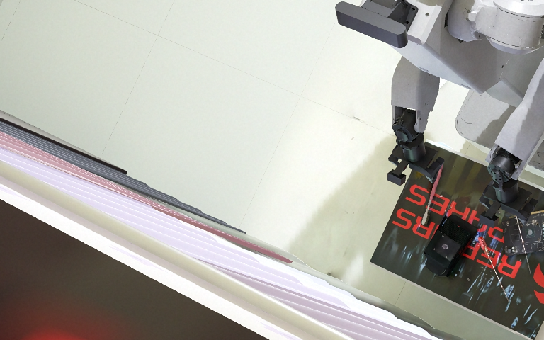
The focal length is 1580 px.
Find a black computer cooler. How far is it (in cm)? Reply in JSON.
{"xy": [456, 227], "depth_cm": 445.5}
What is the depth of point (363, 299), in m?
4.187
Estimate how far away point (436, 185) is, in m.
4.526
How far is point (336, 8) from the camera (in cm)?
339.8
